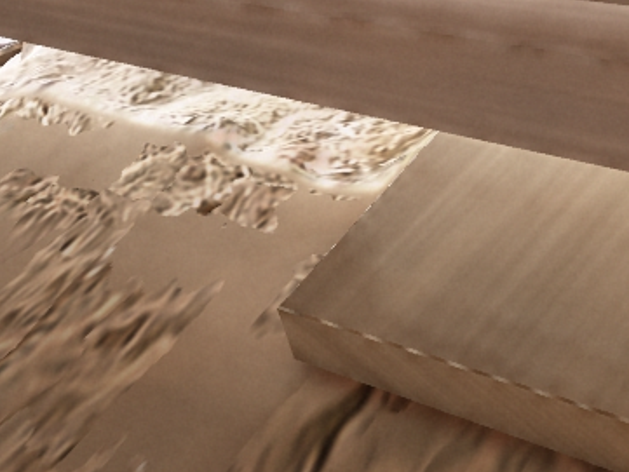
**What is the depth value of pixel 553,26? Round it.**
41 cm.

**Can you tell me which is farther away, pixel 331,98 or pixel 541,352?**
Pixel 331,98.

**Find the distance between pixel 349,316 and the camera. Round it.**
44 cm.

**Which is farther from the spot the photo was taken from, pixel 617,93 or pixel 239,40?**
Pixel 239,40.

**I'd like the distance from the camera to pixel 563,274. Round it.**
44 cm.

